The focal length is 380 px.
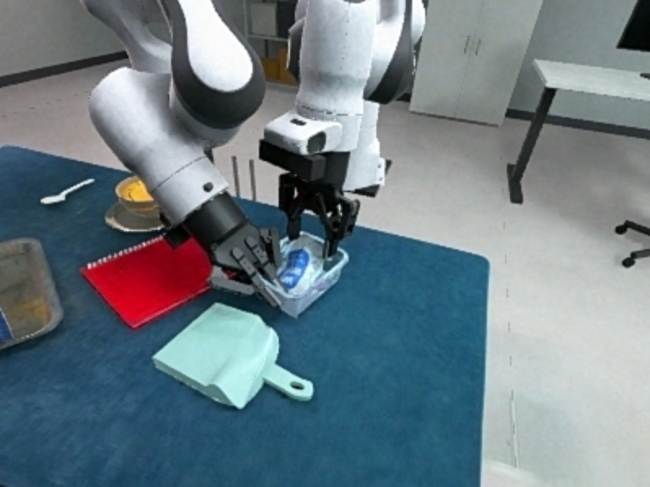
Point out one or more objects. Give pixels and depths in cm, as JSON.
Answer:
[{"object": "light green dustpan", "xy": [235, 342], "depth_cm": 49.3}]

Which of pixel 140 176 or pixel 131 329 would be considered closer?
pixel 140 176

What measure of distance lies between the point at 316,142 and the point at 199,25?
168 mm

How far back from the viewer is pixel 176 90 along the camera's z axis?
0.418m

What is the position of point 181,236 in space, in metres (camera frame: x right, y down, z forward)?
(-0.203, -0.007, 0.544)

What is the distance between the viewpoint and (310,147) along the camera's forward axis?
456 mm

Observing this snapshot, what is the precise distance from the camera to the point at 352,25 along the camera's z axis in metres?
0.427

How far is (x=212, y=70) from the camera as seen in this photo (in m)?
0.403

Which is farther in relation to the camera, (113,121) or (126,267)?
(126,267)

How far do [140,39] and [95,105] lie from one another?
544 millimetres

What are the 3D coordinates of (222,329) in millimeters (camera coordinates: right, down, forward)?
(-141, 120, 517)

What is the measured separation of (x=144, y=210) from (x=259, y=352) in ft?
1.315

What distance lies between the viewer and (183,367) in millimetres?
466

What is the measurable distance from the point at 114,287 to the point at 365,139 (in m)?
0.569

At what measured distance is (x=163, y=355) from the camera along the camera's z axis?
48.3 cm

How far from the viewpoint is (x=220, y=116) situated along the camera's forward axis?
16.80 inches

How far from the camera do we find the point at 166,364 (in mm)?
472
